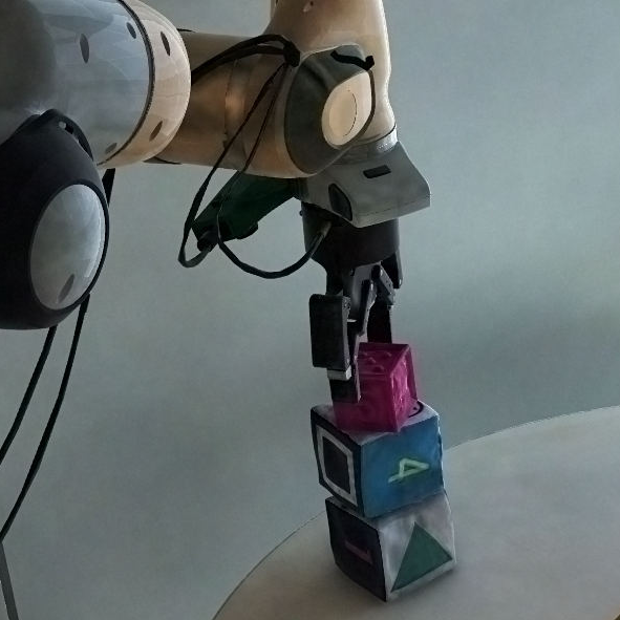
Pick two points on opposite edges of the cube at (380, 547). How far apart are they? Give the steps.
True size ≈ 10.6 cm
Endpoints: (332, 551), (454, 541)
Size in the image = √((454 − 332)² + (551 − 541)²) = 122 px
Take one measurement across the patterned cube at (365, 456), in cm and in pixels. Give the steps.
True size ≈ 11.0 cm
Endpoints: (317, 463), (442, 447)
Size in the image = √((442 − 317)² + (463 − 447)²) = 126 px
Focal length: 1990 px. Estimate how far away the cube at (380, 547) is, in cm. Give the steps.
Distance = focal length × true size / size in the image = 1990 × 10.6 / 122 = 172.9 cm
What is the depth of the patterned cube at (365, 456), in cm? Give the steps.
Distance = focal length × true size / size in the image = 1990 × 11.0 / 126 = 173.7 cm
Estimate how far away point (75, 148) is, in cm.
106.2
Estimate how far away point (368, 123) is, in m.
1.437
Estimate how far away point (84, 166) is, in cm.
106.0
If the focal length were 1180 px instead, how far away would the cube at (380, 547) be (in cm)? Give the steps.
Distance = focal length × true size / size in the image = 1180 × 10.6 / 122 = 102.5 cm
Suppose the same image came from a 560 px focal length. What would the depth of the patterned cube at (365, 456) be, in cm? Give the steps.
Distance = focal length × true size / size in the image = 560 × 11.0 / 126 = 48.9 cm
